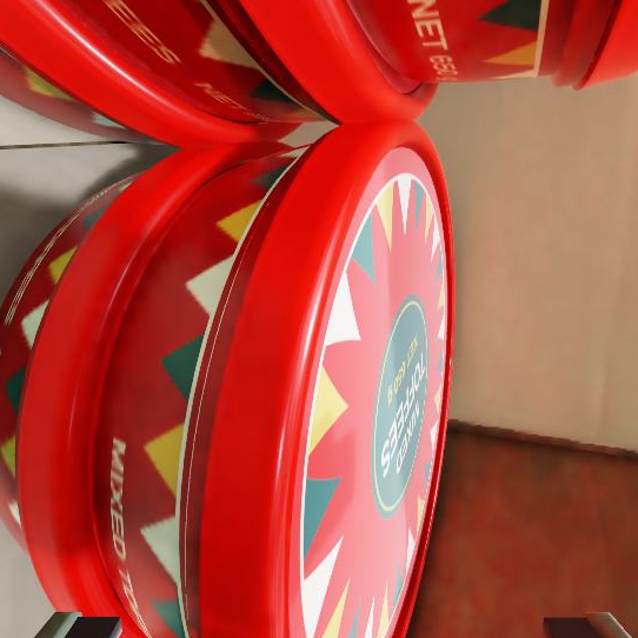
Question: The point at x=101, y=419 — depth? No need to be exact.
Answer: Depth: 4 in.

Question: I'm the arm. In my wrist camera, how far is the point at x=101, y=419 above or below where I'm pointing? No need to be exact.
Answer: Approximately 1 in up.

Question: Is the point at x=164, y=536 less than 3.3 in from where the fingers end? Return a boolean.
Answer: True

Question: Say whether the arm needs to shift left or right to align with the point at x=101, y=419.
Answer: I'm going with left.

